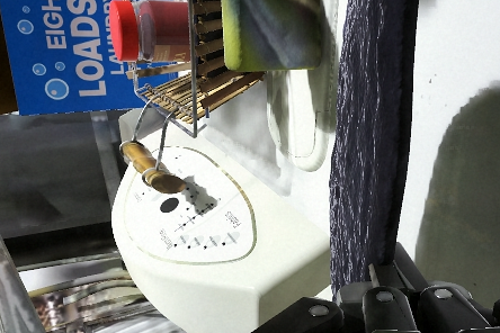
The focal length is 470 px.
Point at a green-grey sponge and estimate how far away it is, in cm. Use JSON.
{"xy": [275, 23], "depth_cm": 36.5}
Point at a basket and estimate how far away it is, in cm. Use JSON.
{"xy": [238, 84], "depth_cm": 46.2}
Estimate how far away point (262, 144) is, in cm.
53.5
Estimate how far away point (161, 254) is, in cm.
51.2
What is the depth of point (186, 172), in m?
0.641
